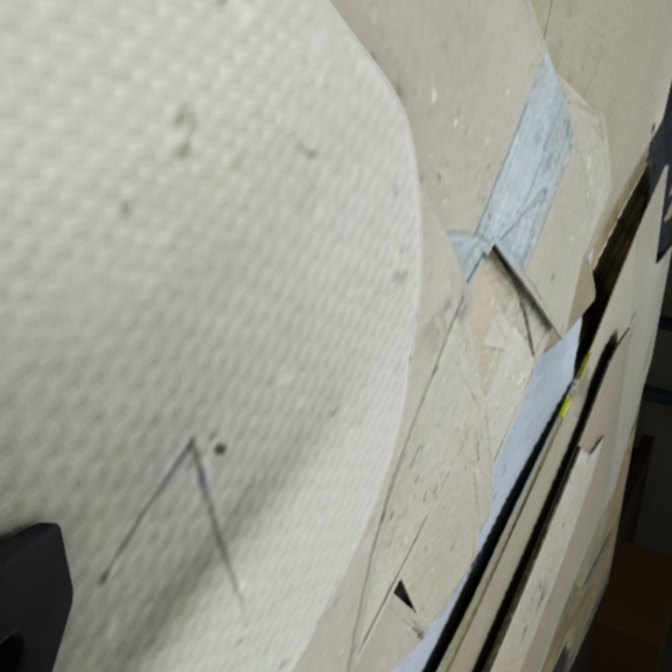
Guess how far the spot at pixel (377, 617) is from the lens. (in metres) 0.245 metres or so.
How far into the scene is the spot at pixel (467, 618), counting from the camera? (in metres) I'd say 0.387 metres.
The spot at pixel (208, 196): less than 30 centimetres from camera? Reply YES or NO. YES
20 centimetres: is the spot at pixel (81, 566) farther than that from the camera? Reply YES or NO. NO
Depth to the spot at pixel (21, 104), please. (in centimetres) Close to 9.1 centimetres.
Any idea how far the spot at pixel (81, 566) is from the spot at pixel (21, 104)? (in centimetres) Close to 6.8 centimetres.
